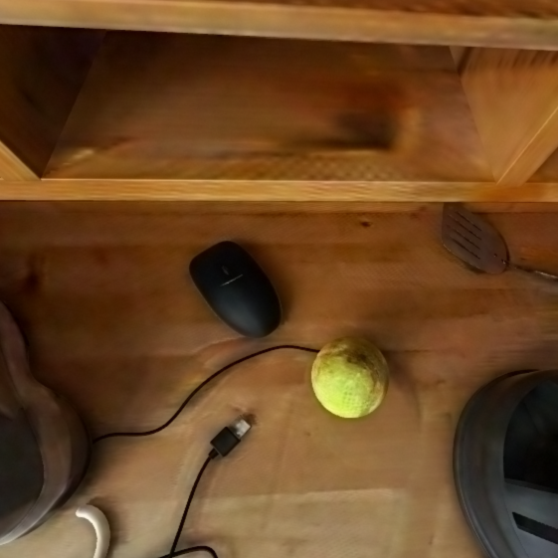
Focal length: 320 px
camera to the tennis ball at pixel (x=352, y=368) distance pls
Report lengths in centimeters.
22.4
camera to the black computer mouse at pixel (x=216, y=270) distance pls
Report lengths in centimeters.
31.3
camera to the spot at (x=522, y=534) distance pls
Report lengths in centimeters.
17.3
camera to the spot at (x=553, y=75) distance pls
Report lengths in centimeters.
12.3
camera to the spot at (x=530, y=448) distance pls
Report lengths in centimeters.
22.0
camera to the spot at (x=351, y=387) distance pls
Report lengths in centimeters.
22.1
